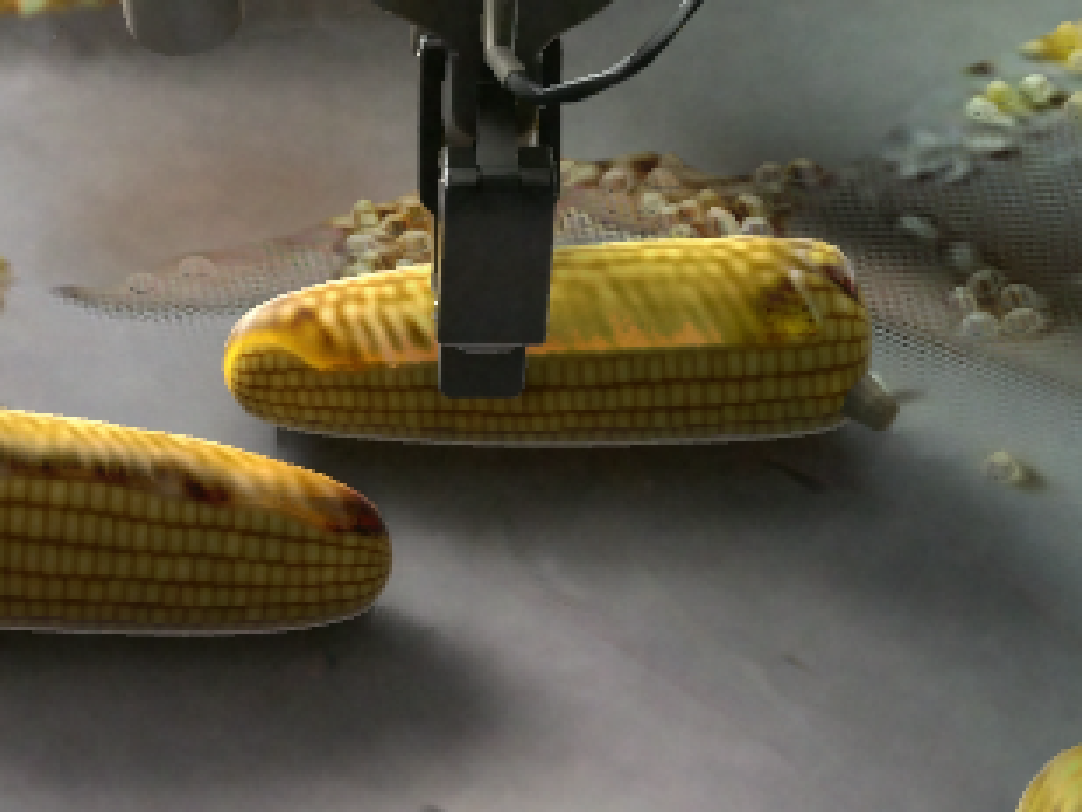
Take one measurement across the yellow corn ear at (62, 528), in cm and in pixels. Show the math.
True size ≈ 5.3 cm
Edge pixels: (58, 629), (67, 417)
Size in the image = √((67 - 58)² + (629 - 417)²) = 212 px
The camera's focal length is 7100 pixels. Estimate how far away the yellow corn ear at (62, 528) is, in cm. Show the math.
Depth = focal length × true size / size in the image = 7100 × 5.3 / 212 = 177.5 cm
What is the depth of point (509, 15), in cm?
166.5
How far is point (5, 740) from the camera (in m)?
1.751
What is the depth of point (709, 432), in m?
1.829
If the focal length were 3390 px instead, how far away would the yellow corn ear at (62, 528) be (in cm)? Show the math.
Depth = focal length × true size / size in the image = 3390 × 5.3 / 212 = 84.8 cm
